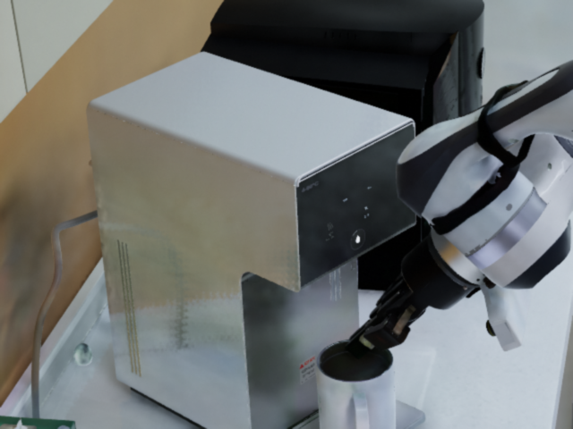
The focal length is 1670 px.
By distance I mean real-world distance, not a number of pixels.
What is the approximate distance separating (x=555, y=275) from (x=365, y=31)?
0.42 metres

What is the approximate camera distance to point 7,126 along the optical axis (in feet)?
6.24

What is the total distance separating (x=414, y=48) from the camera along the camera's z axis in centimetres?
209.3

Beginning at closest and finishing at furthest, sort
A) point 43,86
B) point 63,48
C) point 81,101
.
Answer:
point 63,48
point 43,86
point 81,101

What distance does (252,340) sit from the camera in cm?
179.0

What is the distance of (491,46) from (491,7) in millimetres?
70

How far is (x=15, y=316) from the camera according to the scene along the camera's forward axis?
6.436ft

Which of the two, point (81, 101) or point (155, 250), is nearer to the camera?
point (155, 250)

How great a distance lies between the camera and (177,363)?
1889 millimetres

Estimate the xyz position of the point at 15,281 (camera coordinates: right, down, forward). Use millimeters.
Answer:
(-316, 79, 1955)

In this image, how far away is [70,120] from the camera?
2.10 m

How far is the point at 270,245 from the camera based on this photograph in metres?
1.69

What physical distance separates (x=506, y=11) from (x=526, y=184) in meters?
1.29

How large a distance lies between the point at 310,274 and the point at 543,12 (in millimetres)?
1276

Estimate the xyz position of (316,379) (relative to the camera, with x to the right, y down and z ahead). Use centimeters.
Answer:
(3.4, 18.7, 189.0)

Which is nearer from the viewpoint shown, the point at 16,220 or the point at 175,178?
the point at 175,178

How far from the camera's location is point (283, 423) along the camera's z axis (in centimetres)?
187.1

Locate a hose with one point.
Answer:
(38,325)
